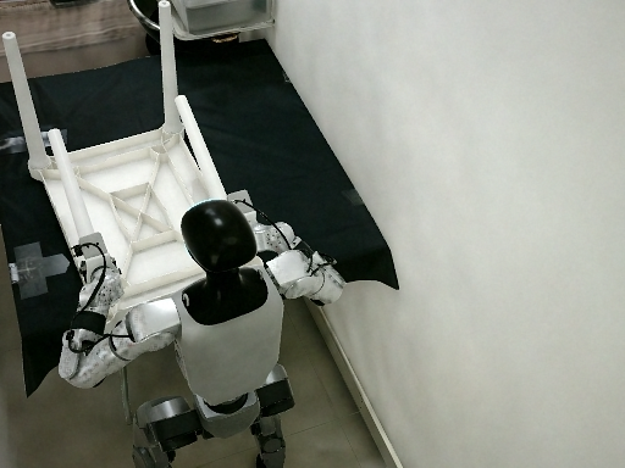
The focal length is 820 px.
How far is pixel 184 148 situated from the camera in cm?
221.0

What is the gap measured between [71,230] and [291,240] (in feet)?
2.000

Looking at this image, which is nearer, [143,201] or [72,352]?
[72,352]

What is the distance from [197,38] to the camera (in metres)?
2.403

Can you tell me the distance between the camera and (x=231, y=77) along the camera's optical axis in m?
2.469

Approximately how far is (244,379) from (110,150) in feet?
2.872

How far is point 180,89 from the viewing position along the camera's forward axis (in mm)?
2413

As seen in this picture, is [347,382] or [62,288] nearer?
[62,288]

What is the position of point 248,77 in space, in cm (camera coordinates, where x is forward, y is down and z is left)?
(247.5, -47.6, 19.5)

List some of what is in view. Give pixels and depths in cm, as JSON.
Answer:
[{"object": "white table leg", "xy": [61, 152], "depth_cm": 185.8}]

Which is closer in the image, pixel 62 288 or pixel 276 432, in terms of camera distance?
pixel 62 288

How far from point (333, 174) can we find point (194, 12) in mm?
624

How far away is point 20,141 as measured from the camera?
7.272 ft

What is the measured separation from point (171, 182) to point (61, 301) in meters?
0.450

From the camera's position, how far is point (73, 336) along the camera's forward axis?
5.113 feet

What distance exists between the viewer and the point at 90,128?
7.461 feet

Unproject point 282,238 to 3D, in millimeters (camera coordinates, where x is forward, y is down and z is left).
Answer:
(1736, 9, 64)

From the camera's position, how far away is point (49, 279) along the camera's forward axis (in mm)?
1922
